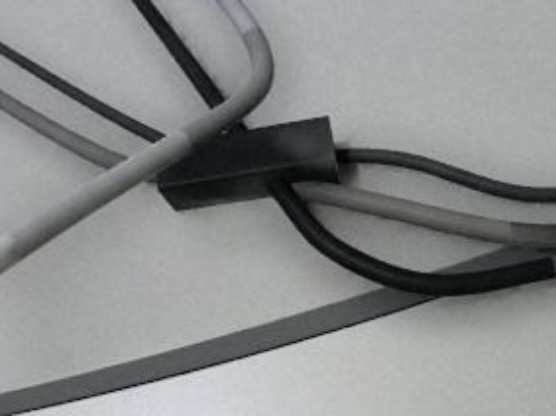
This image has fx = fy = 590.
Prompt: Let me know the depth of the grey cable at [140, 163].
Response: 121 mm

Prompt: Looking at this photo, what's the depth of the spot at [24, 409]?
Response: 125 mm

Prompt: How far apart, point to point, are the spot at [230, 385] and the grey cable at [140, 163]?
Response: 51 mm

Prompt: The spot at [500, 326] or the spot at [44, 144]: which one is nearer the camera?
Response: The spot at [500, 326]

Prompt: If I'm looking through this camera, how far away is the spot at [287, 104]?
Response: 149 mm

Prompt: Report the point-to-point distance between the spot at [44, 144] and the spot at [287, 104].
Response: 70 mm

Prompt: depth check: the spot at [460, 356] vs the spot at [16, 10], which is farther
Response: The spot at [16, 10]

Prompt: Is the spot at [230, 385] less than 200 mm away from where the picture was taken?
Response: Yep

